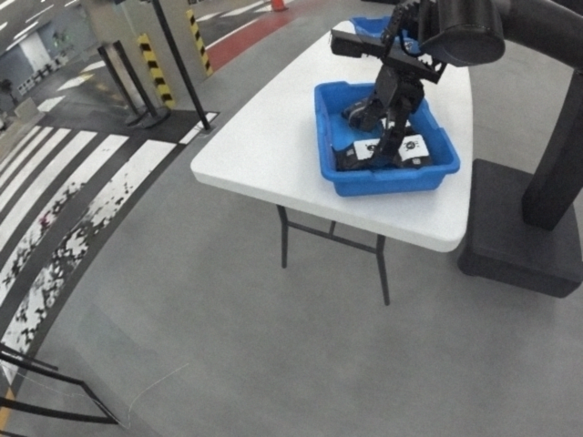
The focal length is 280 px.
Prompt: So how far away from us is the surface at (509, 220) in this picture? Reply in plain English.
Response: The distance between the camera and the surface at (509, 220) comes out to 36.3 inches.

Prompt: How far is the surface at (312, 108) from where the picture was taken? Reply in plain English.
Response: Looking through the camera, the surface at (312, 108) is about 27.0 inches away.

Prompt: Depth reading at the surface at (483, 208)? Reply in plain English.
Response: The depth of the surface at (483, 208) is 39.0 inches.

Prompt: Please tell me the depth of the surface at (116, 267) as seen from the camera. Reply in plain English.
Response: The surface at (116, 267) appears at a camera distance of 56.3 inches.

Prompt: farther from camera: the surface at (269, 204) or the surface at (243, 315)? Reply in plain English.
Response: From the camera's viewpoint, the farther of the surface at (269, 204) and the surface at (243, 315) is the surface at (269, 204).

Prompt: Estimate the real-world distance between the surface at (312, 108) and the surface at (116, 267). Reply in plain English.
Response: Measured point to point, the surface at (312, 108) and the surface at (116, 267) are 56.4 inches apart.

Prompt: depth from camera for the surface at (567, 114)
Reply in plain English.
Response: The depth of the surface at (567, 114) is 21.8 inches.

